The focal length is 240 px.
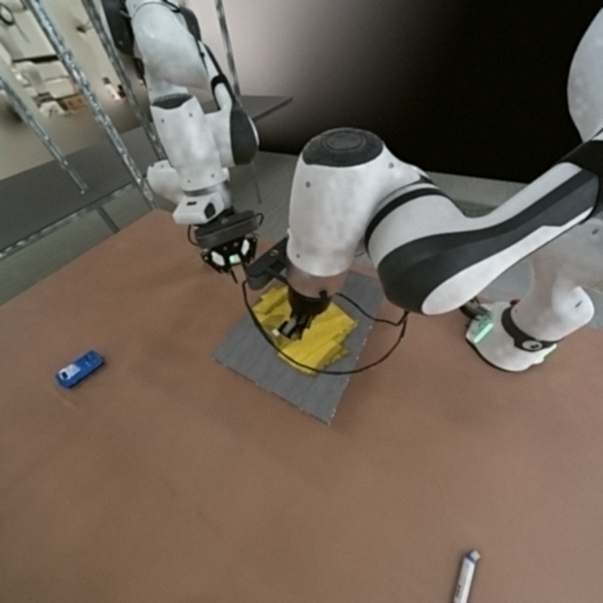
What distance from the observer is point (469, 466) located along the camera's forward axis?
1.755 feet

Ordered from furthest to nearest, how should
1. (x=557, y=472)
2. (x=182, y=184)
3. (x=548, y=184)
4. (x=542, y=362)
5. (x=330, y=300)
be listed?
(x=542, y=362), (x=557, y=472), (x=182, y=184), (x=330, y=300), (x=548, y=184)

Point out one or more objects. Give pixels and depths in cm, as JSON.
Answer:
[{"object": "board", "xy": [317, 402], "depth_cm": 55.6}, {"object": "small blue block", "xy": [67, 379], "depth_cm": 69.0}]

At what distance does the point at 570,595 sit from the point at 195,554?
689 millimetres

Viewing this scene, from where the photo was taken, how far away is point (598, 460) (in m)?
0.527

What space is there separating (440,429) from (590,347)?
545 mm

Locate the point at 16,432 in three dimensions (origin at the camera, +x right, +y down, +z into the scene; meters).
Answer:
(-0.780, 0.357, 0.643)

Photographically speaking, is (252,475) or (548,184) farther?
(252,475)

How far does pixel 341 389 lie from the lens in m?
0.572

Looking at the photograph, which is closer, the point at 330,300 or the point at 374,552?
the point at 330,300

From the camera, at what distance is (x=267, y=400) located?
0.654 metres

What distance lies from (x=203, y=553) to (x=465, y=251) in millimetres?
699

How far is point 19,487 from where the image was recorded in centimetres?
56.3

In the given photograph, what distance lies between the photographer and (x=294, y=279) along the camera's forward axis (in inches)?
12.32

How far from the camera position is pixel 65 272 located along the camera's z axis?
1061 mm

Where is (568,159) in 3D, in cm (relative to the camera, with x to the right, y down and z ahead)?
(19.6, -10.4, 17.3)

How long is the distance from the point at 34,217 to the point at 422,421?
87.31 inches

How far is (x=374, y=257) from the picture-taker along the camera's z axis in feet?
0.838
